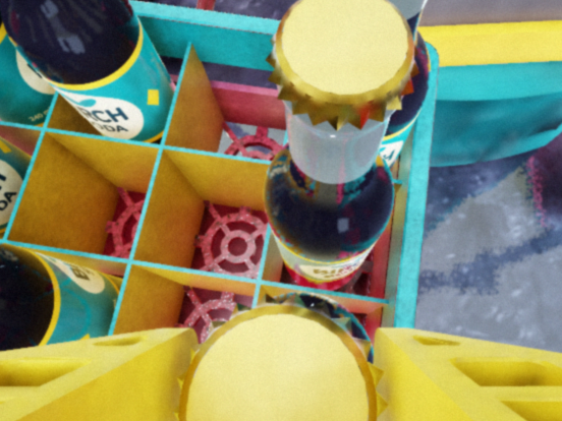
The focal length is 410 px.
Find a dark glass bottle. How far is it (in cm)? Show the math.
Location: (318, 385)
Endpoints: (176, 417), (382, 398)
Apparent size = √((382 − 176)² + (417 − 398)²) = 207 px
Actual size ≈ 2.7 cm
Depth = focal length × actual size / apparent size = 410 × 2.7 / 207 = 5.3 cm
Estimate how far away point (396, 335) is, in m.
0.06
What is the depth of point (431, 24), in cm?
53.0
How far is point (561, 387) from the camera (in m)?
0.04
